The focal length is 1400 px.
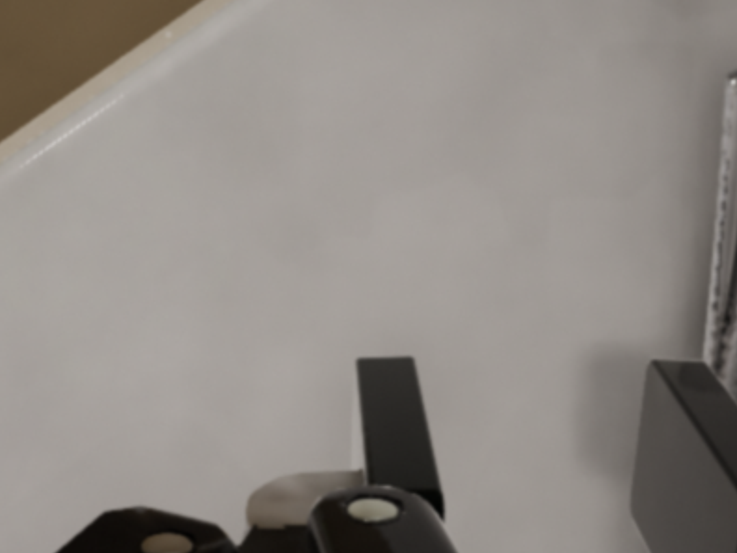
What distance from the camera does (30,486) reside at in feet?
0.750

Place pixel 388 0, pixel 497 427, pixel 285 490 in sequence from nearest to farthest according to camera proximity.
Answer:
pixel 285 490
pixel 388 0
pixel 497 427

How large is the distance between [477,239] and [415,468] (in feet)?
0.278

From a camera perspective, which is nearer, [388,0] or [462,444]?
[388,0]

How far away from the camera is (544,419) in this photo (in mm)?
228

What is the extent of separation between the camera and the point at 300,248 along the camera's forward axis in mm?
217

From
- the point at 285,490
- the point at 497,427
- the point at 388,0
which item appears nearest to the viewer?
the point at 285,490

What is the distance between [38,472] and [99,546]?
4.62 inches

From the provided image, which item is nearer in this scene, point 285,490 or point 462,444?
point 285,490

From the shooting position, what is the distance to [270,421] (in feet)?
0.743

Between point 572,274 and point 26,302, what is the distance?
0.281 feet

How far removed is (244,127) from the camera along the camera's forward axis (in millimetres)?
210

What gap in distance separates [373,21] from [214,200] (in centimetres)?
3.6

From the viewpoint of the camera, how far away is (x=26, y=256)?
0.216m

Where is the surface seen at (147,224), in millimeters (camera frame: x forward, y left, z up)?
(215, 34, 8)

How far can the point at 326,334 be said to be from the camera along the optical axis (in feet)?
0.727

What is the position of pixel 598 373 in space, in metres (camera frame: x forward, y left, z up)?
(0.226, -0.037, -0.016)

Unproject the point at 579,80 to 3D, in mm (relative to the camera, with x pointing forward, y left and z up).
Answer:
(210, -31, 29)

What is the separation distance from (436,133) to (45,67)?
0.228 metres

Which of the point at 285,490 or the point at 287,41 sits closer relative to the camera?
the point at 285,490

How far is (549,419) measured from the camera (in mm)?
228

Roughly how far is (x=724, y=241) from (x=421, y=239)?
4.6cm

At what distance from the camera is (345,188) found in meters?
0.214
